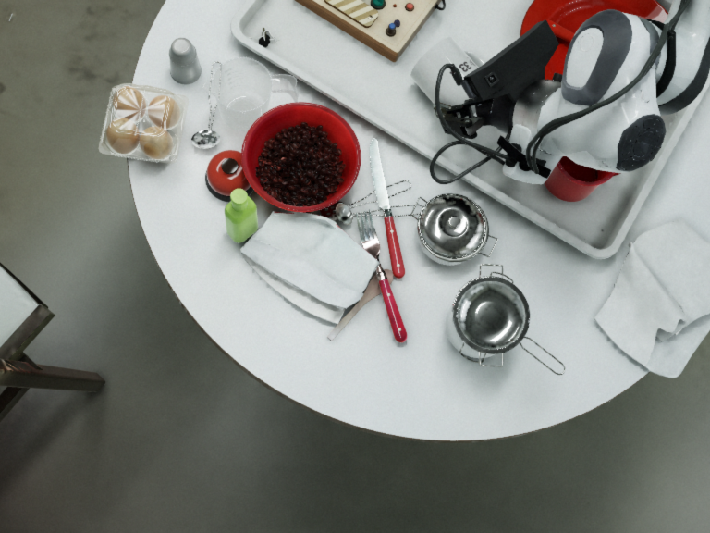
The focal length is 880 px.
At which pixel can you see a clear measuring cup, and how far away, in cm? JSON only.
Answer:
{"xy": [253, 83], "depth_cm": 124.8}

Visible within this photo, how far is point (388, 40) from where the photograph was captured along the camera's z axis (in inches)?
50.57

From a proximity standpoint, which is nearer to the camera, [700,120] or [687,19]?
[687,19]

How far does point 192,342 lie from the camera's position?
1.90 meters

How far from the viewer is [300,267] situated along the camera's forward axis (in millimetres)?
1178

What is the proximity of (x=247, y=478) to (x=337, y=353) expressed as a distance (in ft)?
2.48

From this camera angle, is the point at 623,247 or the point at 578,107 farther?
the point at 623,247

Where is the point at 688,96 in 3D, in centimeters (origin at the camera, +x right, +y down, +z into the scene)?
(39.8, -20.3, 105.2)

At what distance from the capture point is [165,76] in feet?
4.17

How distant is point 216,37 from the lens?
1.30 m

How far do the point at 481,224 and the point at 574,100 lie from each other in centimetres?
24.0

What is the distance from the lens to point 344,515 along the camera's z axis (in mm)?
1824

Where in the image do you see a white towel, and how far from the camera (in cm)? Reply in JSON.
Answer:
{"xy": [689, 272], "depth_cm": 123.1}

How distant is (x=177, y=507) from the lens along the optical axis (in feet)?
5.89

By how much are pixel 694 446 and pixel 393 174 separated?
1106mm

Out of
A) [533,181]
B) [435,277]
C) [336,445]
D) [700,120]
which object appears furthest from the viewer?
[336,445]

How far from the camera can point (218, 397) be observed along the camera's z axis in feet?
6.14

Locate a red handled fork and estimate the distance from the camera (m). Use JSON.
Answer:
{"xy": [400, 333], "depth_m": 1.176}

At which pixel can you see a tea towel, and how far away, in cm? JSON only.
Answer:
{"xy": [328, 285], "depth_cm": 117.4}

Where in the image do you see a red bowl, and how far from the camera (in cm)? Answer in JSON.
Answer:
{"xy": [292, 117], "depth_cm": 122.9}

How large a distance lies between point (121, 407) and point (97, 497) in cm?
18.7

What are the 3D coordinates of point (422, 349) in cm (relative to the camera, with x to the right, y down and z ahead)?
(9.2, 11.2, 118.9)
